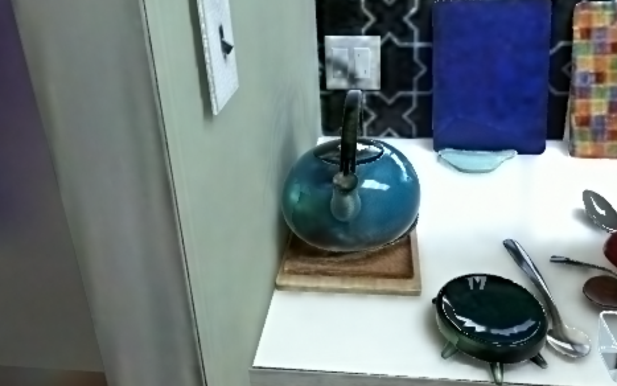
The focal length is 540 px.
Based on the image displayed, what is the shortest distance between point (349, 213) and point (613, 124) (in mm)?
657

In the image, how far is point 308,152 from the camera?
82.1cm

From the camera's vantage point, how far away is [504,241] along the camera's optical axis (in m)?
0.85

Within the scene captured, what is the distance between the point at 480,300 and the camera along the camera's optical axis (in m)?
0.71

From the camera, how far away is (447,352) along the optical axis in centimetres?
65.9

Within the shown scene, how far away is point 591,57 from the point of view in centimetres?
101.8

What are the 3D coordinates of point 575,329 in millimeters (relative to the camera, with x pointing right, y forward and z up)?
(329, 680, -162)

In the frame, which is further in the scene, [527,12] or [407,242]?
[527,12]

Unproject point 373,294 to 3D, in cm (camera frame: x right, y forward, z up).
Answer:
(9.3, 76.5, -13.3)

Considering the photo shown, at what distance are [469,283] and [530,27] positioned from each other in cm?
58.1

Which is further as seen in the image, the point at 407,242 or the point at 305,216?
the point at 407,242

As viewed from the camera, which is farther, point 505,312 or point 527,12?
point 527,12

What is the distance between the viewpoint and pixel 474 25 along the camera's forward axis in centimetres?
103.8

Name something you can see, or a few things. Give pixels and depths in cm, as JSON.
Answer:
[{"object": "cutting board", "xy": [471, 111], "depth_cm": 109.1}, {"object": "blue kettle", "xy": [377, 198], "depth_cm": 73.9}, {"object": "long metal spoon", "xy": [572, 347], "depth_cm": 66.0}, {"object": "dark green container", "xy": [474, 307], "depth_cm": 69.9}]

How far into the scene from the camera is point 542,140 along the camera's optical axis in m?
1.09

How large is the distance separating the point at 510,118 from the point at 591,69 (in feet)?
0.59

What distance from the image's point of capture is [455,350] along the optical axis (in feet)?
2.16

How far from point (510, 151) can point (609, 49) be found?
0.895 ft
